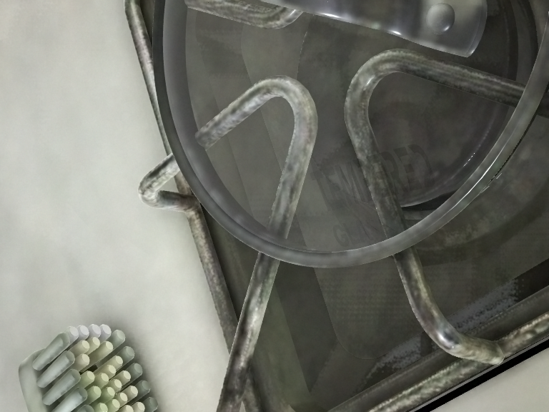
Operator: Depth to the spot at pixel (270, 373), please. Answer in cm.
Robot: 48 cm, roughly.
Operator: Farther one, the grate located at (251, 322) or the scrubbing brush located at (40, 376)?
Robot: The farther one is the scrubbing brush.
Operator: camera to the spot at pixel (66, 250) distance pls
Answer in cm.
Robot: It's about 56 cm away.
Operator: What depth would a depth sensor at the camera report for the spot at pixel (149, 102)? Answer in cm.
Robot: The spot at pixel (149, 102) sits about 53 cm away.
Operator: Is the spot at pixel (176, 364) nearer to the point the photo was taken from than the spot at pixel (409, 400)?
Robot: no
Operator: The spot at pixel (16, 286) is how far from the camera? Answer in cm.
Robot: 59 cm.
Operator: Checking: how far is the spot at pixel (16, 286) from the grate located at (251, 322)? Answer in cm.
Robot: Approximately 19 cm.
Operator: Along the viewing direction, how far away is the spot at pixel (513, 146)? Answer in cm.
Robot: Maybe 36 cm.
